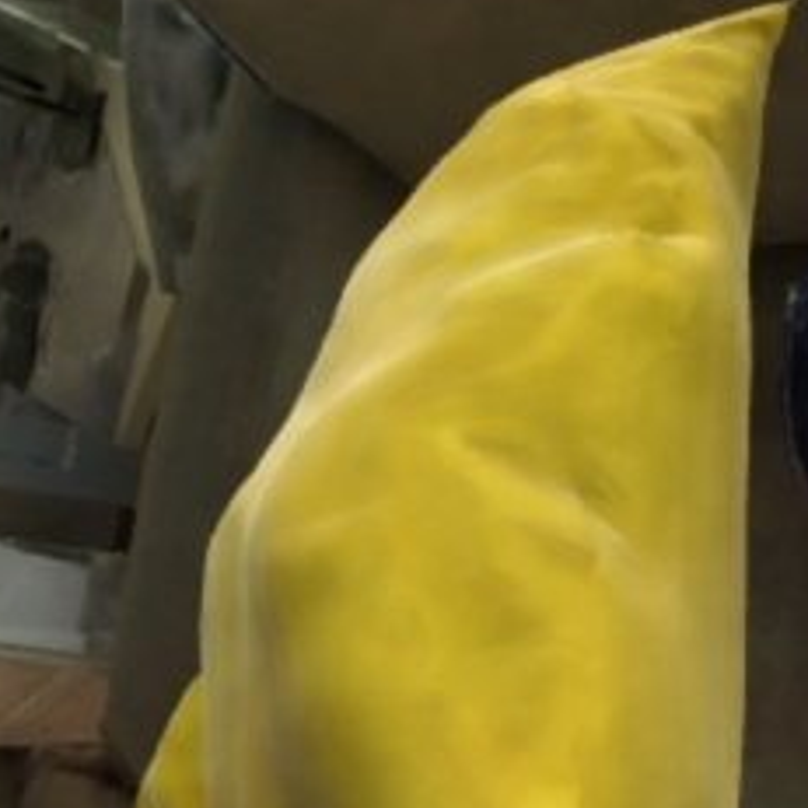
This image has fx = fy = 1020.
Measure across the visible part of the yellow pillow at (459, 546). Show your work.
Actual size ≈ 13.4 cm
Edges: (217, 529), (744, 567)
Apparent size = sqrt((744 - 217)^2 + (567 - 529)^2) = 528 px
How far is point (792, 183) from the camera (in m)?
0.648
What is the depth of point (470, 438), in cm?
19.1
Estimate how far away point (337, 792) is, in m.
0.154
